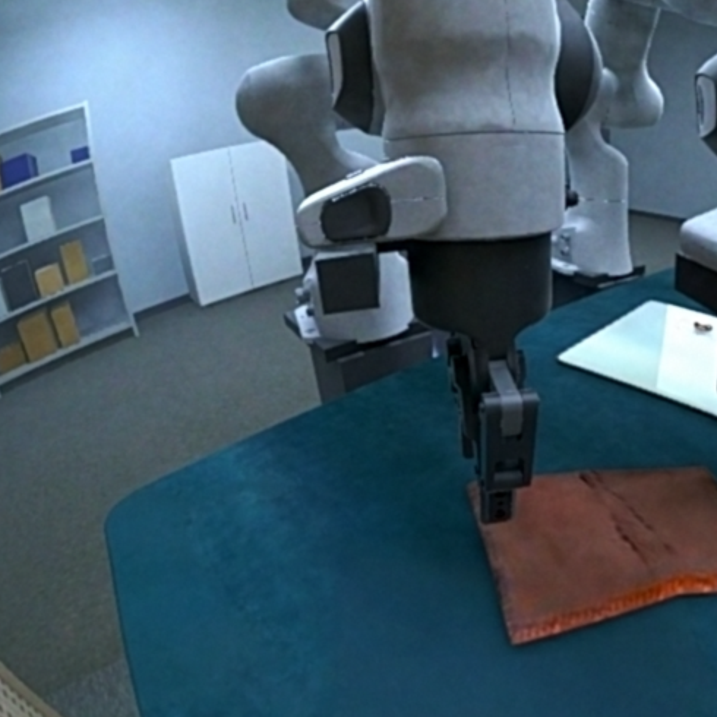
Nearer to camera: the reddish-brown pouch at x=584, y=524, or the whiteboard at x=646, y=335? Reply in plain English.
Of the whiteboard at x=646, y=335 and the reddish-brown pouch at x=584, y=524, the one nearer the lens is the reddish-brown pouch.

Say the depth of the spot at pixel x=616, y=581. Reply in plain English.
The spot at pixel x=616, y=581 is at a depth of 23.9 cm.

Looking at this photo, what's the depth of the spot at pixel x=414, y=190? Reply in plain English.
The spot at pixel x=414, y=190 appears at a camera distance of 19.6 cm.

Tell me whether the spot at pixel x=550, y=572 is closer to the camera than the spot at pixel x=539, y=15.
no

Range to the spot at pixel x=546, y=89? Reply in plain English.
From the look of it, the spot at pixel x=546, y=89 is 18.2 cm from the camera.

I want to know how far the spot at pixel x=237, y=555 is from the camera. Reply in plain English.
Looking through the camera, the spot at pixel x=237, y=555 is about 33.7 cm away.

